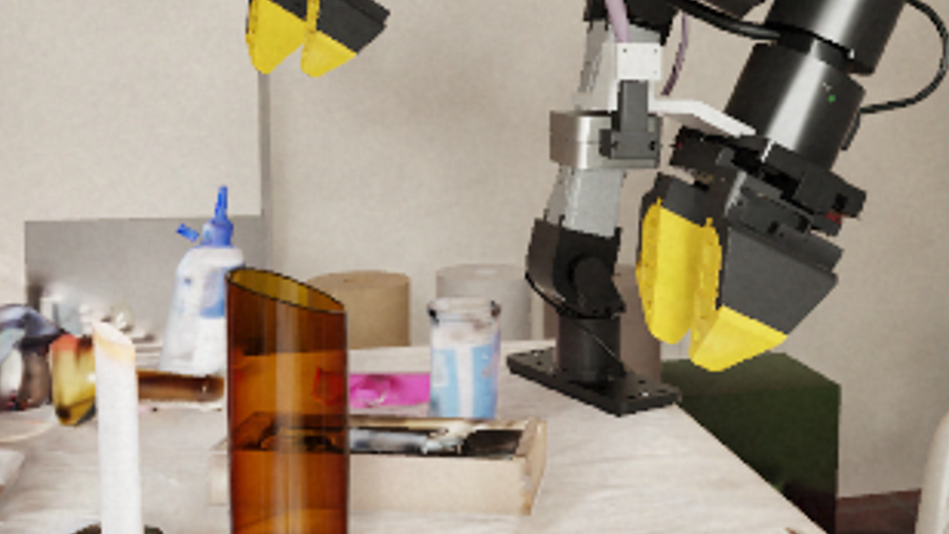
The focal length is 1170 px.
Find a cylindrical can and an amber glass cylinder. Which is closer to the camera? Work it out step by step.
Cylindrical can: pixel (465, 360), depth ≈ 93.5 cm
Amber glass cylinder: pixel (302, 360), depth ≈ 64.5 cm
Comparison: 64.5 < 93.5
Closer to the camera: amber glass cylinder
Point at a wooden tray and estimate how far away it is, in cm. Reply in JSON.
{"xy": [376, 480], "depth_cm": 80.4}
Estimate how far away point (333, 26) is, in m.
0.892
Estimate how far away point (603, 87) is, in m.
0.494
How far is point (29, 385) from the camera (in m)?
1.007
